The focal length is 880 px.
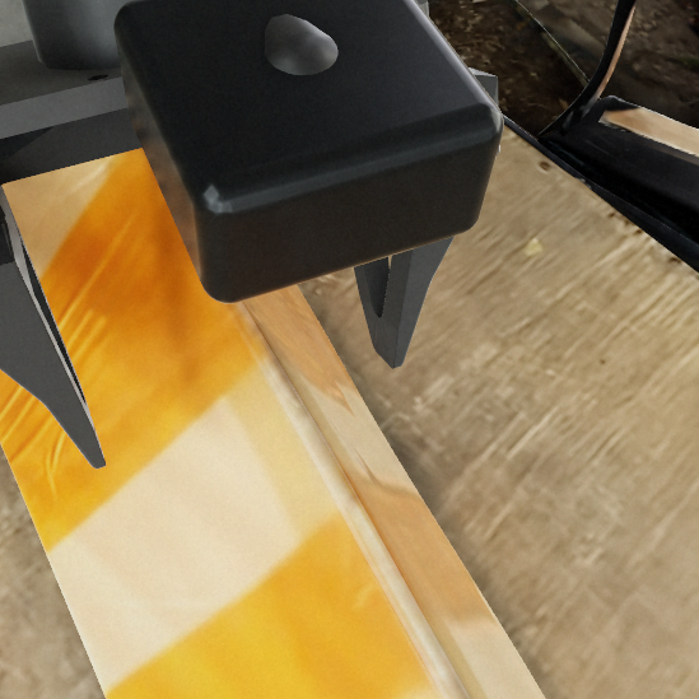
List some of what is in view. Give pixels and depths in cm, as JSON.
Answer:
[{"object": "plain cardboard strip", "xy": [615, 117], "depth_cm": 70.6}]

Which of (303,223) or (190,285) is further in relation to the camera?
(190,285)

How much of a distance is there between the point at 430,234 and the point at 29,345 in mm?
103

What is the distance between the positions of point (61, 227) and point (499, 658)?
0.671ft

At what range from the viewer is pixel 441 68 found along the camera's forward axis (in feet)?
0.378

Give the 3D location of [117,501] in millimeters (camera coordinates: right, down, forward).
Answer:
(-77, 50, 288)

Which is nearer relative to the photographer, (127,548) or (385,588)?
(385,588)

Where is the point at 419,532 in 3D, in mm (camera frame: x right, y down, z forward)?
(23, 61, 292)

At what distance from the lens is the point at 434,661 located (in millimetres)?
214

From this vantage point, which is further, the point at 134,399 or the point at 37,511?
the point at 37,511

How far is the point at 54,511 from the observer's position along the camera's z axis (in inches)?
12.24

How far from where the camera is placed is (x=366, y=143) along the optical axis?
0.351ft

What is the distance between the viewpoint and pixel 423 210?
0.388ft

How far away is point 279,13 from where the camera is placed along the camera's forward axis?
12.0cm

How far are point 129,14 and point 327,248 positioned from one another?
4.2 cm

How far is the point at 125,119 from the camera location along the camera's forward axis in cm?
21.4

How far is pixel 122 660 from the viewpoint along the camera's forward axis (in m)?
0.290

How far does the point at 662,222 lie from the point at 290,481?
0.534 m
